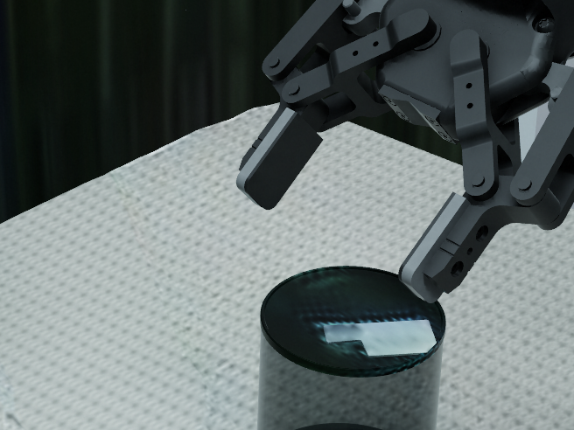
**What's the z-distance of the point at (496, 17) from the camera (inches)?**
26.5

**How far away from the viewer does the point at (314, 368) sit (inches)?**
29.1

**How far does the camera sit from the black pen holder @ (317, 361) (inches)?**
29.2

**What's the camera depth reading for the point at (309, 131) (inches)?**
27.9

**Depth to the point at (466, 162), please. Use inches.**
25.5

